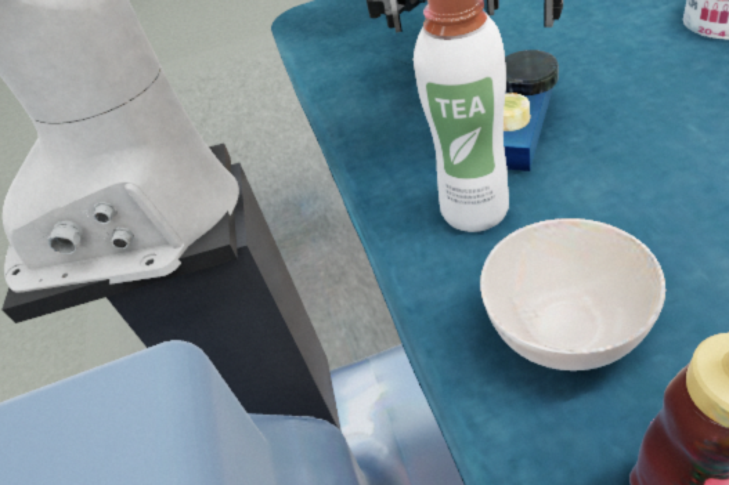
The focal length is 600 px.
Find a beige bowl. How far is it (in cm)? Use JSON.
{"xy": [545, 286], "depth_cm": 45.9}
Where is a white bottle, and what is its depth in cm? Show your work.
Position in the image: (466, 120)
Endpoints: (426, 116), (503, 114)
Size in pixels = √((503 − 426)² + (116 − 114)²) = 77 px
True size ≈ 5.9 cm
Distance from the camera = focal length × true size / size in pixels = 600 × 5.9 / 77 = 46.0 cm
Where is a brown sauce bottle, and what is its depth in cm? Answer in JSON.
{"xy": [695, 467], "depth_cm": 27.8}
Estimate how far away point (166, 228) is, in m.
0.52
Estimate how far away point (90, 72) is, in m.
0.44
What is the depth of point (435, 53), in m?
0.41
